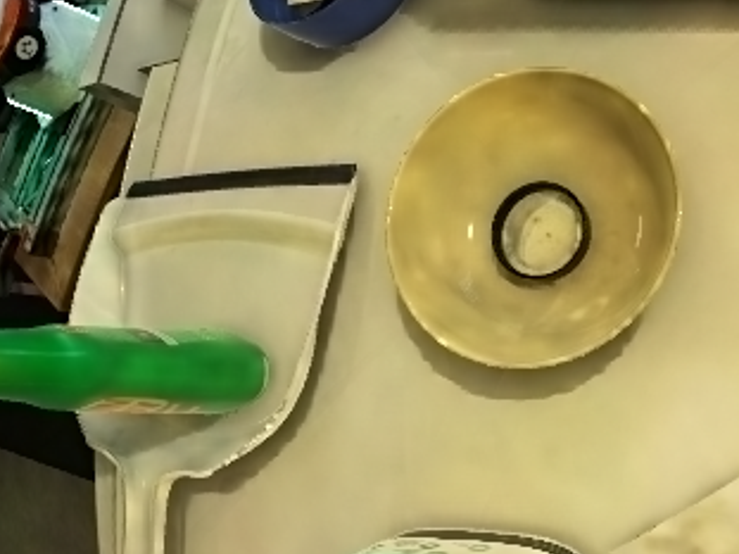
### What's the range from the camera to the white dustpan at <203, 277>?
18.6 inches

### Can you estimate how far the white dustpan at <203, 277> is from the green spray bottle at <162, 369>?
4.6 inches

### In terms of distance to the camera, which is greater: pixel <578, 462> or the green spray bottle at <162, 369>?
the green spray bottle at <162, 369>

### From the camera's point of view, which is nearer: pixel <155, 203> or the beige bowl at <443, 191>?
the beige bowl at <443, 191>

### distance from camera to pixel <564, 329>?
12.3 inches

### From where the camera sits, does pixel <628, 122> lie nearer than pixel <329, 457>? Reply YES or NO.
YES

